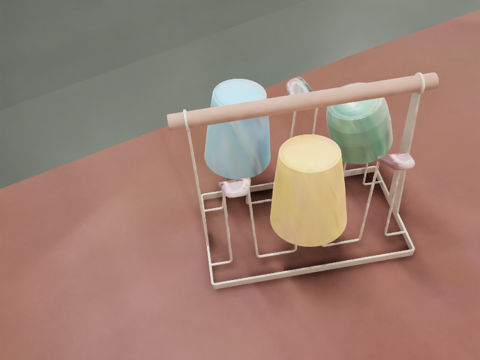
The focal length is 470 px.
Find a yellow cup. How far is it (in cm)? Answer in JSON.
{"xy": [302, 169], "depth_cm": 39.6}
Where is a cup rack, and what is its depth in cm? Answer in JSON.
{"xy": [226, 114], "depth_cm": 40.0}
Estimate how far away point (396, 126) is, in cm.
64.6
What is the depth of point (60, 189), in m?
0.616
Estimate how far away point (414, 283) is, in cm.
49.4
